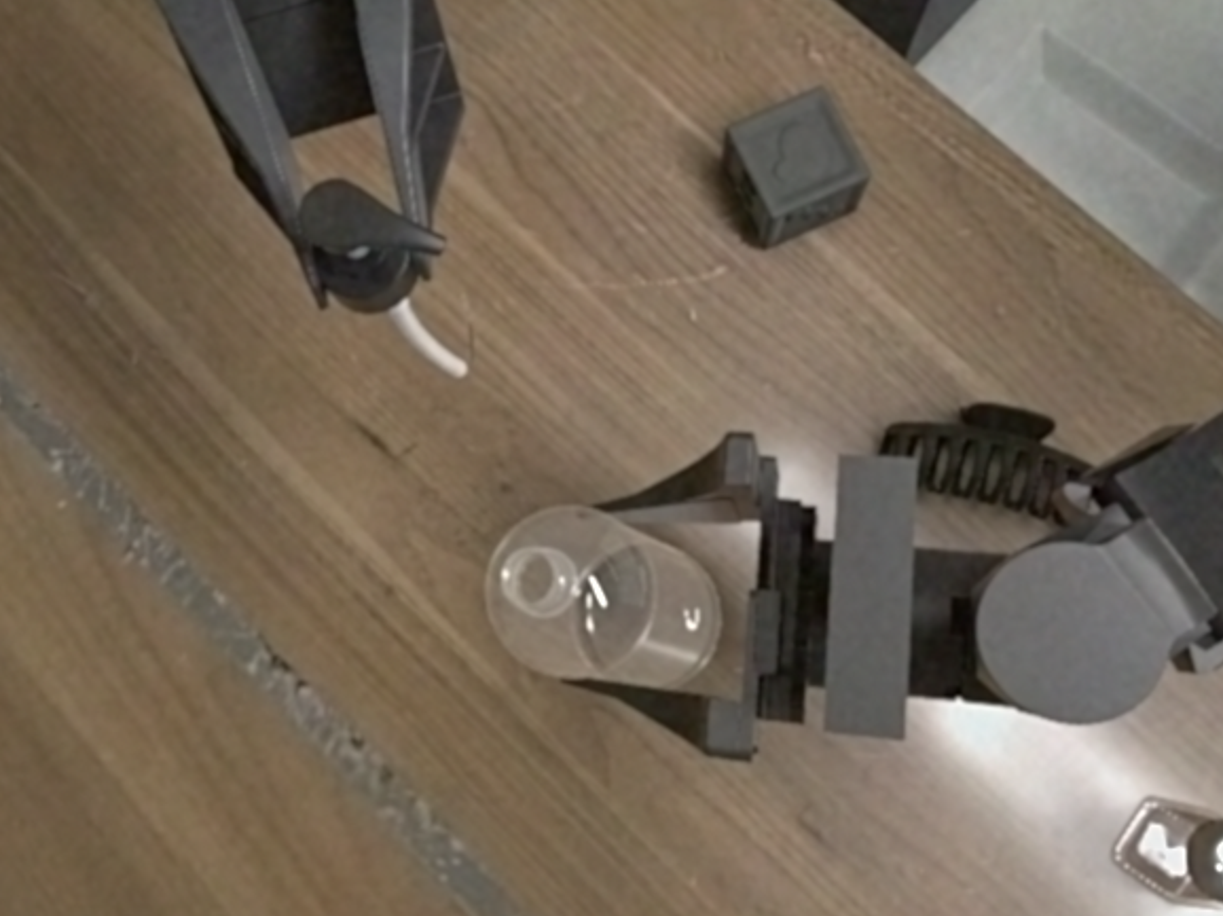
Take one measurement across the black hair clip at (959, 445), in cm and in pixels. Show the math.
Real size ≈ 8.6 cm
Opposite edges: (887, 427), (1070, 475)
Size in pixels = √((1070 − 887)² + (475 − 427)²) = 189 px
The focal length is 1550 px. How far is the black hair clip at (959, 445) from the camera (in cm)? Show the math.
Distance = focal length × real size ÷ size in pixels = 1550 × 8.6 ÷ 189 = 70.5 cm
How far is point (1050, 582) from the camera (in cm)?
49.0
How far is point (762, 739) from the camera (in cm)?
75.4
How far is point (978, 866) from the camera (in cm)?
72.8
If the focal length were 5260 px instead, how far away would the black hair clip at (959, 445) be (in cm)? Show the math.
Distance = focal length × real size ÷ size in pixels = 5260 × 8.6 ÷ 189 = 239.3 cm
